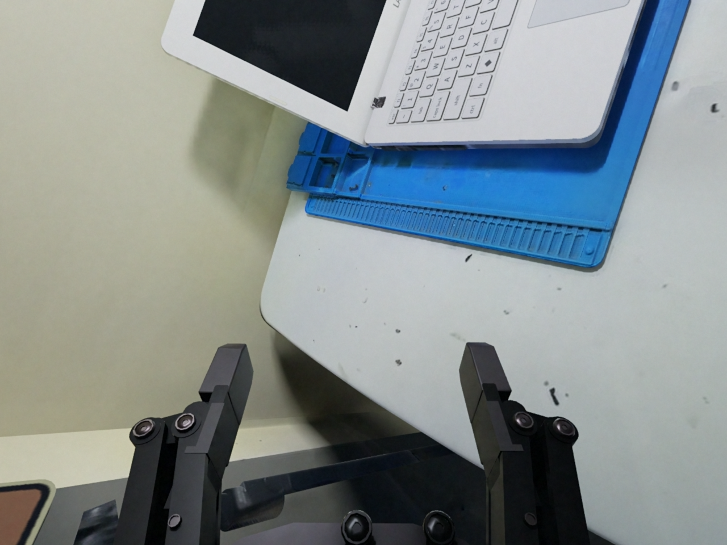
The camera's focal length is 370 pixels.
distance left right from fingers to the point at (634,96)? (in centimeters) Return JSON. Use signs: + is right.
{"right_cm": 17.0}

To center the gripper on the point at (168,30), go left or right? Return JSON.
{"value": "left"}

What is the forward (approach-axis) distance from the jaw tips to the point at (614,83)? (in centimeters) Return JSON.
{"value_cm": 16.0}

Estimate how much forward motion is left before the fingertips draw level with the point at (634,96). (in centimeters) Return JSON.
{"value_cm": 16.7}

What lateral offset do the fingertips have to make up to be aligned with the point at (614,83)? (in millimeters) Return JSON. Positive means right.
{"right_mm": 151}

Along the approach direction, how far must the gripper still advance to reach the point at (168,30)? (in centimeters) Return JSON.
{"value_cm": 28.0}

